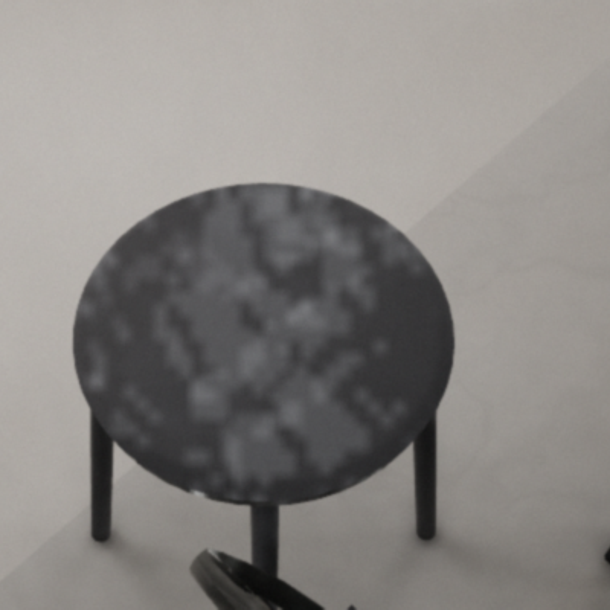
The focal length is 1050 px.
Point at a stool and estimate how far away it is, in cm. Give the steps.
Location: (177, 339)
Edge pixels: (75, 359), (442, 397)
Size in the image = √((442 − 75)² + (397 − 359)²) = 369 px
Physical size ≈ 30.8 cm
Distance = focal length × physical size ÷ size in the image = 1050 × 30.8 ÷ 369 = 87.6 cm
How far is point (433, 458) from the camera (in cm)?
110.2
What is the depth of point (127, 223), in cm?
156.7
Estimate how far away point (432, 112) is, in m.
1.693
